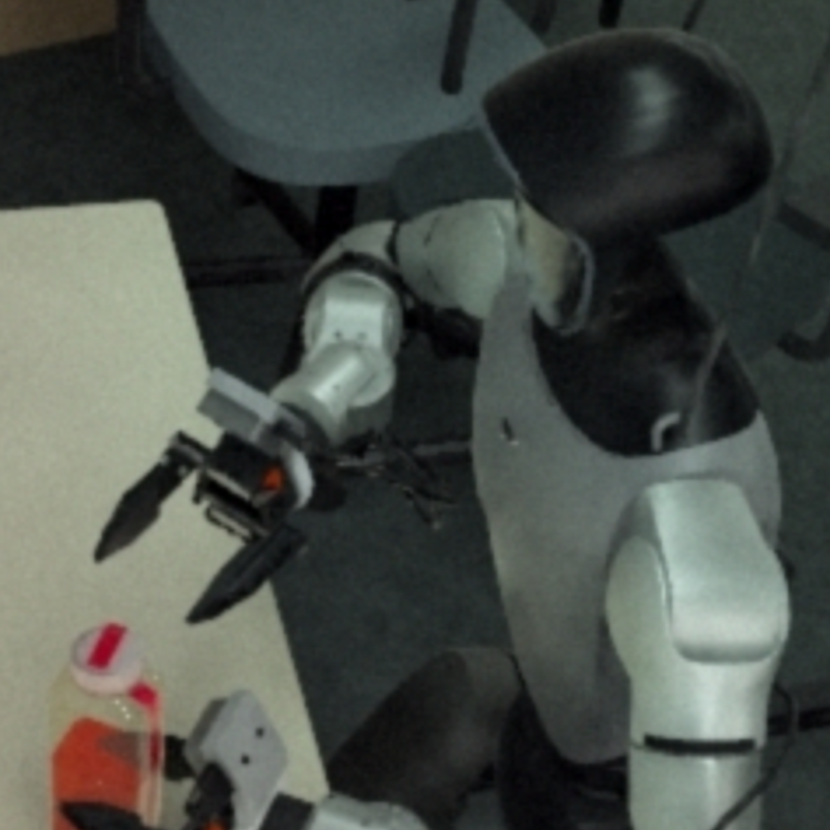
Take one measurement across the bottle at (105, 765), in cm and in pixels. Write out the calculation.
True size: about 6.1 cm
Edges: (49, 765), (160, 765)
Size in pixels = 160 - 49 = 111 px
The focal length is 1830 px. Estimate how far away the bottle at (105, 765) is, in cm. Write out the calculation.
Depth = focal length * true size / size in pixels = 1830 * 6.1 / 111 = 100.6 cm
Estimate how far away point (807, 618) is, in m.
2.37
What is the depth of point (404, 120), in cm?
220.9
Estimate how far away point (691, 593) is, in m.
0.89
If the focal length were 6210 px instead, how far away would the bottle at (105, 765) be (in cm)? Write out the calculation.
Depth = focal length * true size / size in pixels = 6210 * 6.1 / 111 = 341.3 cm
